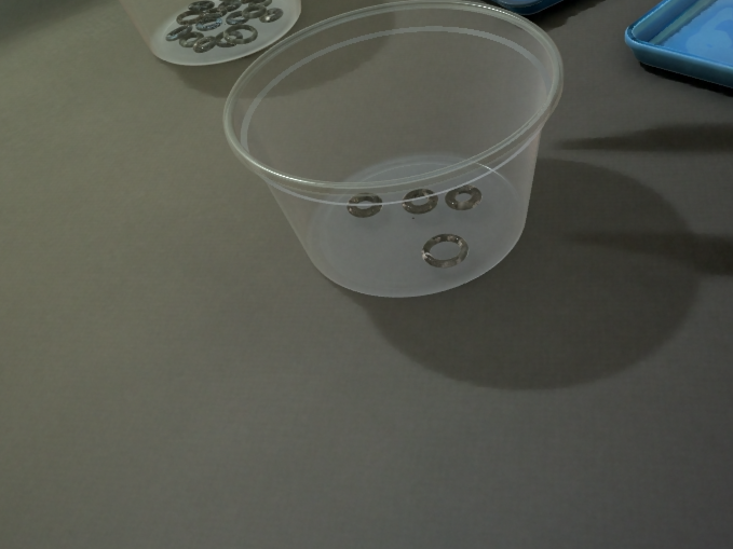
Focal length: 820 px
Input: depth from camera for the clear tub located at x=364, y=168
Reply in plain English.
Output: 0.354 m or so.
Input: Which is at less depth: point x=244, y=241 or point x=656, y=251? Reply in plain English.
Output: That would be point x=656, y=251.
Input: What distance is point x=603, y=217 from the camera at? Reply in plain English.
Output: It's 0.309 m away.
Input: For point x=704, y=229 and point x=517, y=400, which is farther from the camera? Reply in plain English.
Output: Probably point x=704, y=229.
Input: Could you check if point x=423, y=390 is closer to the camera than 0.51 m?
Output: yep
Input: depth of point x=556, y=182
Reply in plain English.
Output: It's about 0.328 m away.
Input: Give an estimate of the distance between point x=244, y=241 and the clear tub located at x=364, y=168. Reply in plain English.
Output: About 0.061 m.
